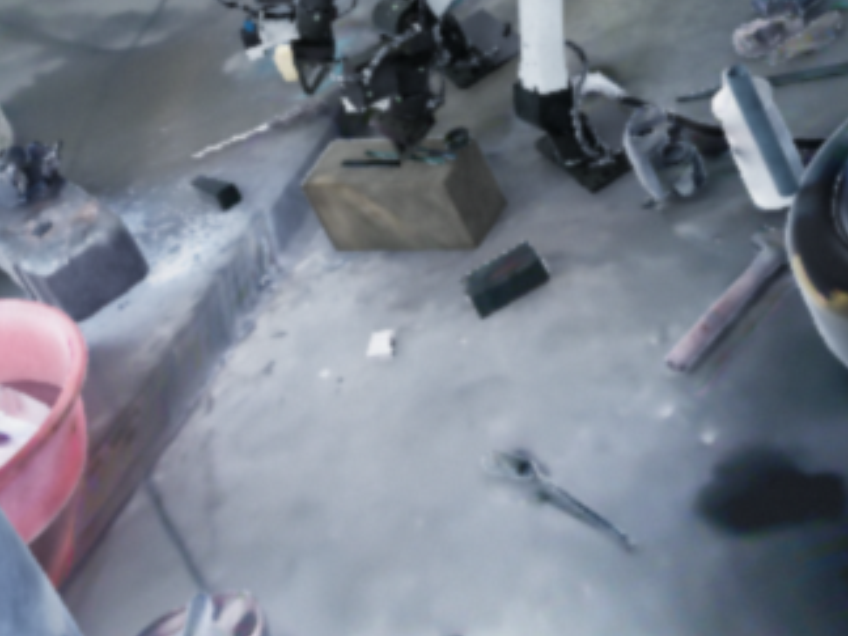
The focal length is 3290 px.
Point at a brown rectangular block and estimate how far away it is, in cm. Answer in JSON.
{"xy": [399, 213], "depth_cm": 488.5}
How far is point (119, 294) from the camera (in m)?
5.147
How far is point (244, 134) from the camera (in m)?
5.373
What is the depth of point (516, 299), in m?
4.724
